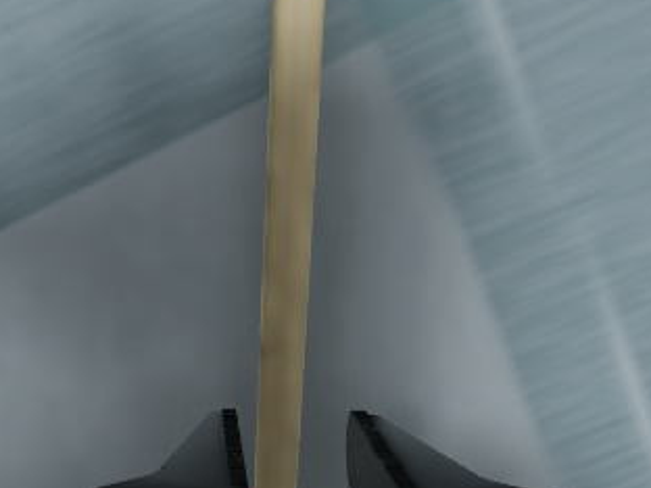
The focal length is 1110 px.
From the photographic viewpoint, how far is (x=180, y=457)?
10.4 centimetres

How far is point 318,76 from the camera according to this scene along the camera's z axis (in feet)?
0.41

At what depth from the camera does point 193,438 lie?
0.368ft

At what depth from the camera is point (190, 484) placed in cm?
9.5

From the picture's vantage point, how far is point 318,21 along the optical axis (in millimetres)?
124

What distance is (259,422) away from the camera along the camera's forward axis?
13.6cm

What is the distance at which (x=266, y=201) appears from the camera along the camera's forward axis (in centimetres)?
13.0
